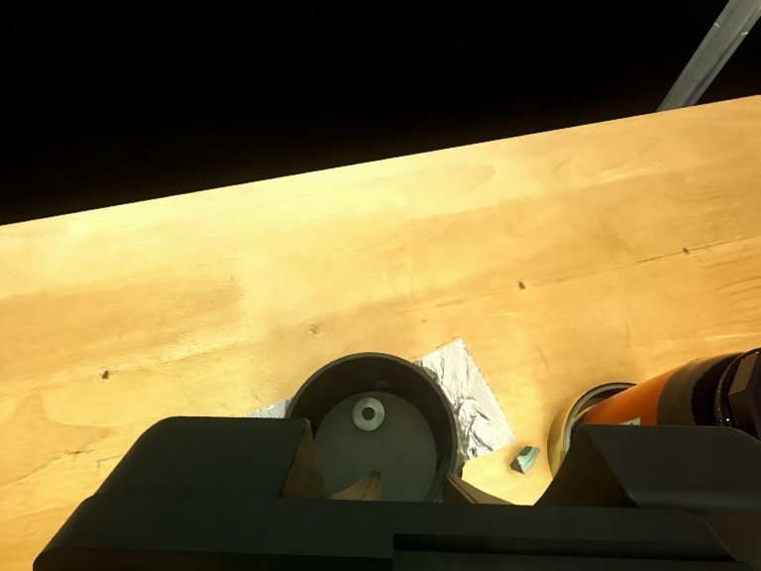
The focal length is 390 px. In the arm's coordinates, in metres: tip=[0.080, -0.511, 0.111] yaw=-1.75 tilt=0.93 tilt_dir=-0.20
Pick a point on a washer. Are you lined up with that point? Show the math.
Washer: at (357, 412)
Going straight down, the gripper lands at: (401, 489)
Error right in the picture ≈ -0.028 m
Error up in the picture ≈ 0.041 m
Picture right, in the arm's axes = (cos(yaw), sin(yaw)) = (cos(-1.75), sin(-1.75)) = (-0.178, -0.984)
Picture up, in the arm's axes = (-sin(yaw), cos(yaw)) = (0.984, -0.178)
Move = error right * picture right + error up * picture up = -0.028 * (-0.178, -0.984) + 0.041 * (0.984, -0.178) = (0.045, 0.020) m
New position = tip + move = (0.080, -0.511) + (0.045, 0.020) = (0.125, -0.491) m
Distance to move = sqrt(0.045^2 + 0.020^2) = 0.049 m
Lined up (within 0.02 m)? 0.049 >= 0.02, so no
